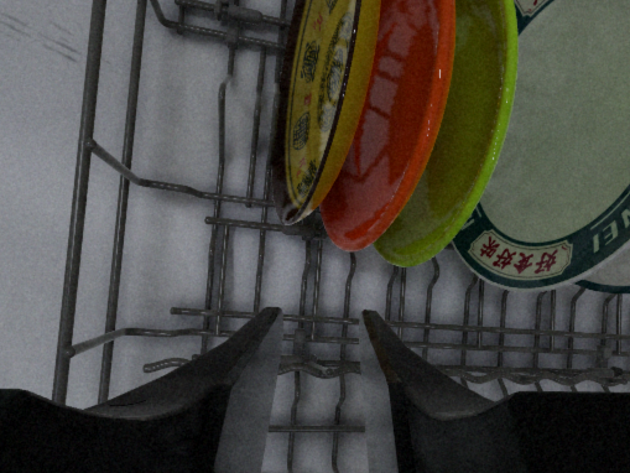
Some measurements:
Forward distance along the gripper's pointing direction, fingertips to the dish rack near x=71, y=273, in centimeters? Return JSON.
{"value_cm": 3.1}
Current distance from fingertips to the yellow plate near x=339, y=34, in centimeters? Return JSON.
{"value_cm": 15.2}
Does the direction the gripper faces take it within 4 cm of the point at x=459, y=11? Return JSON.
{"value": false}
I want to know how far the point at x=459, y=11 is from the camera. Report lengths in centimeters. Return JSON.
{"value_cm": 22.2}
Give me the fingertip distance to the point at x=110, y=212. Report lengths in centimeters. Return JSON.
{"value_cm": 19.0}
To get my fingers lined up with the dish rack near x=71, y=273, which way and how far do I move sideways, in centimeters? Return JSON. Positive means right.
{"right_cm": -10.3}
